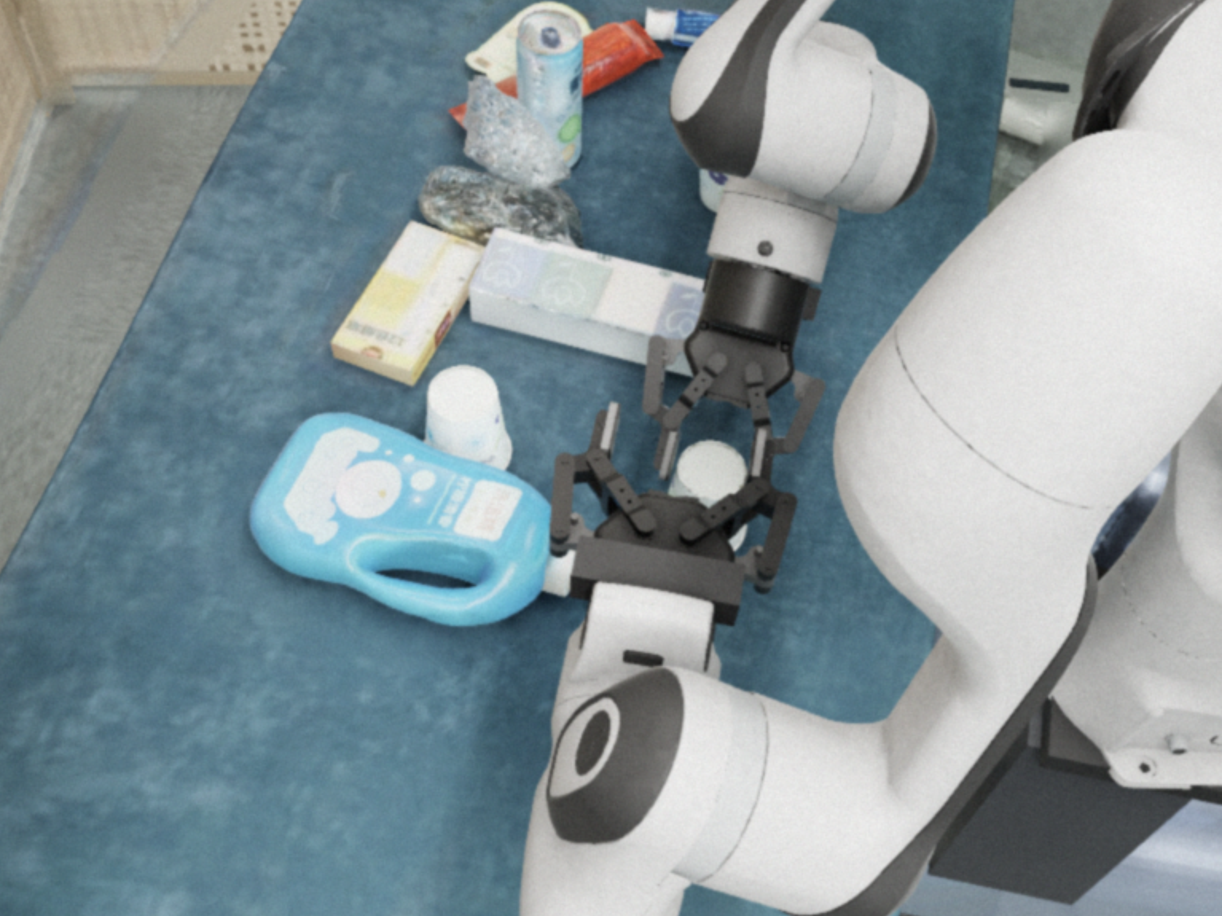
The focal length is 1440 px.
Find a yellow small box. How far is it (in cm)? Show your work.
Pixel: (368, 333)
Endpoints: (372, 278), (449, 327)
Size in pixels = sqrt((449 - 372)^2 + (327 - 278)^2) = 91 px
Actual size: about 7.7 cm
Distance from the camera = focal length * actual size / size in pixels = 1440 * 7.7 / 91 = 121.8 cm
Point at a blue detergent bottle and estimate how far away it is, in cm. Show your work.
Pixel: (349, 481)
Endpoints: (267, 473), (544, 571)
Size in pixels = sqrt((544 - 267)^2 + (571 - 473)^2) = 294 px
Actual size: about 21.9 cm
Distance from the camera = focal length * actual size / size in pixels = 1440 * 21.9 / 294 = 107.3 cm
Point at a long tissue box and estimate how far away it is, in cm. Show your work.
Pixel: (575, 309)
Endpoints: (572, 345), (595, 253)
Size in pixels = sqrt((595 - 572)^2 + (345 - 253)^2) = 95 px
Actual size: about 8.1 cm
Distance from the camera = focal length * actual size / size in pixels = 1440 * 8.1 / 95 = 122.8 cm
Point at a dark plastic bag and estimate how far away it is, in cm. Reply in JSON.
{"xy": [534, 212], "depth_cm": 125.4}
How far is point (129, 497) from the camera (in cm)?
112.2
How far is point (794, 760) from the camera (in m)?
0.673
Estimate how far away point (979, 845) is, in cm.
128.0
